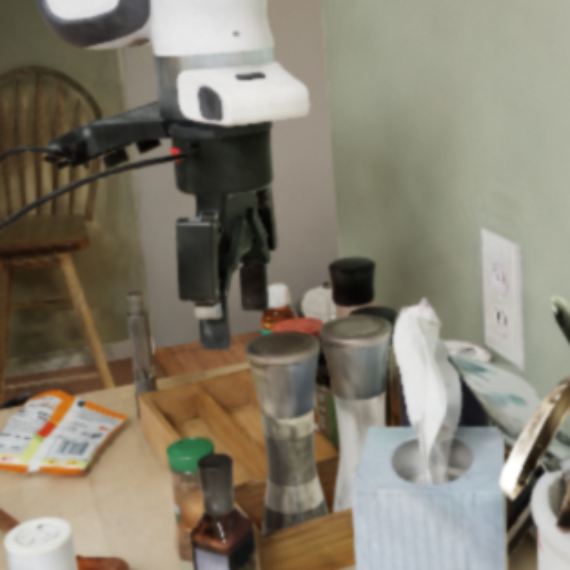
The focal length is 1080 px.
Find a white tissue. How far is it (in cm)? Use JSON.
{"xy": [420, 349], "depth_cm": 86.7}
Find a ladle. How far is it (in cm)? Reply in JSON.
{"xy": [543, 432], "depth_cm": 56.7}
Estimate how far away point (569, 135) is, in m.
0.846
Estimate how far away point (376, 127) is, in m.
1.243
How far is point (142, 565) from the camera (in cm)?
97.3
